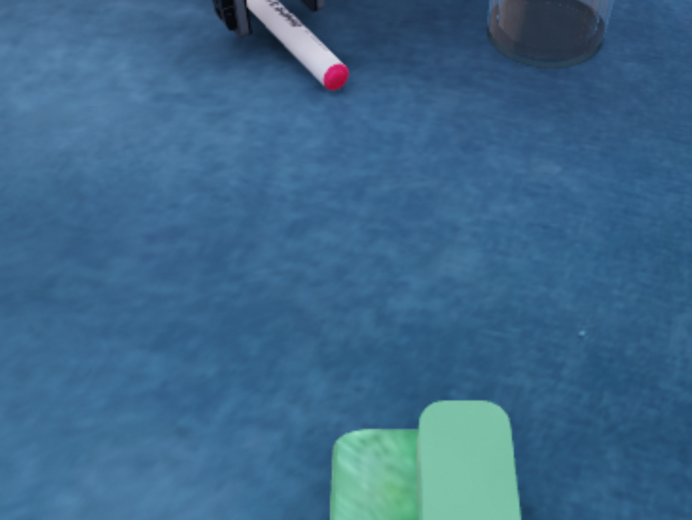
Out of the spot at (270, 19) and the spot at (476, 427), the one further from the camera is the spot at (270, 19).
The straight-line distance between the spot at (270, 19) and the spot at (471, 513) is 34.1 cm.
Of the two, the spot at (323, 74) and the spot at (493, 513), the farther is the spot at (323, 74).
From where the picture was taken, the spot at (366, 496) is about 25.3 cm away.
From the lens, the spot at (471, 513) is about 22.5 cm away.
The distance of the spot at (476, 427) from the spot at (323, 74) is about 25.7 cm.
